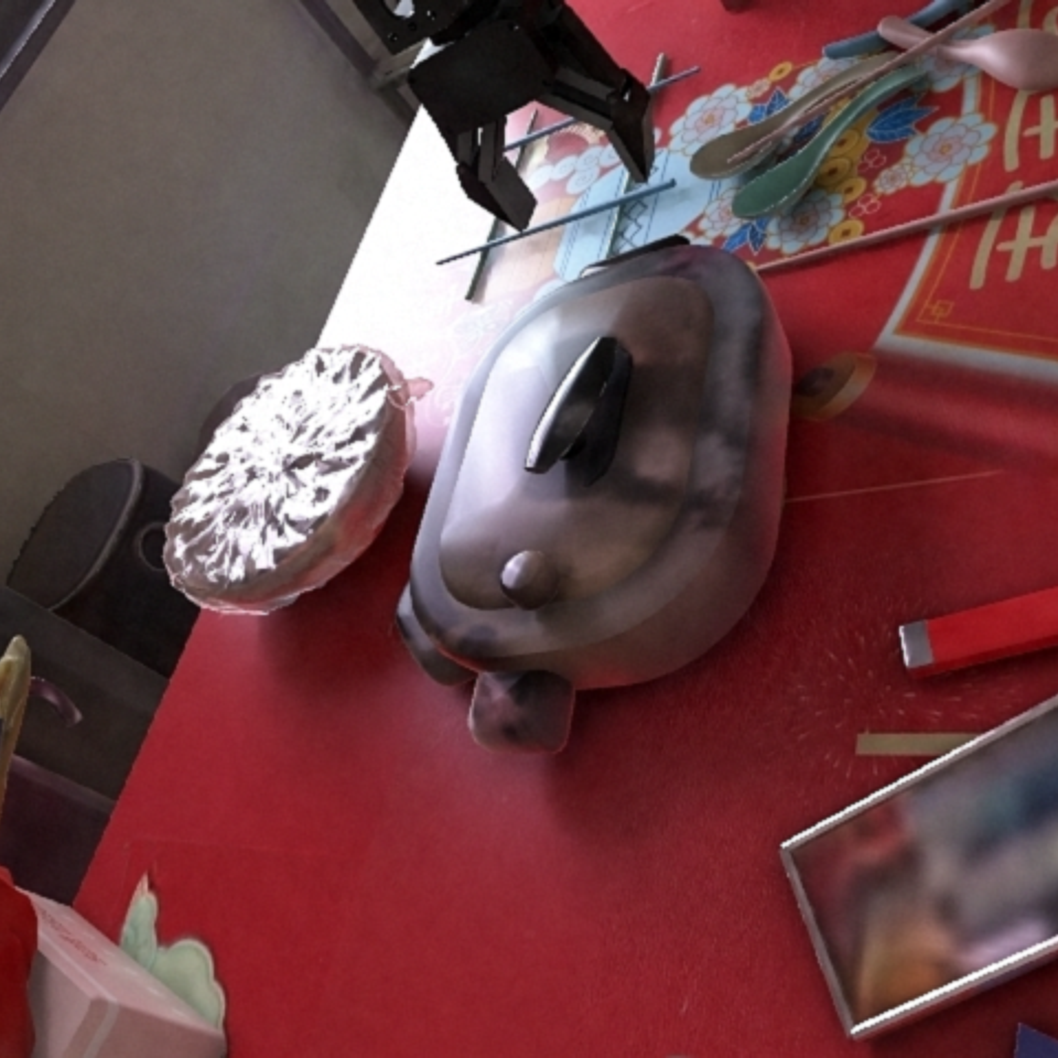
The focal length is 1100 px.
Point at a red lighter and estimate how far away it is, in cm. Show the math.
Position in the image: (1017, 633)
Opposite edges: (997, 602), (1011, 656)
Apparent size = sqrt((1011 - 997)^2 + (656 - 602)^2) = 56 px
Real size ≈ 2.4 cm
Distance from the camera = focal length * real size / apparent size = 1100 * 2.4 / 56 = 47.1 cm
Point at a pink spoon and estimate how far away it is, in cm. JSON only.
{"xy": [999, 49], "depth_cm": 64.4}
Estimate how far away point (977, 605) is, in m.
0.486
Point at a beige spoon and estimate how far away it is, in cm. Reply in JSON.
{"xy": [717, 150], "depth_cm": 76.6}
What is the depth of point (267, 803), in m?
0.693
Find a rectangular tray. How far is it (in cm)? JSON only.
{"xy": [981, 909], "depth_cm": 40.5}
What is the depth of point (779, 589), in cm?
55.2
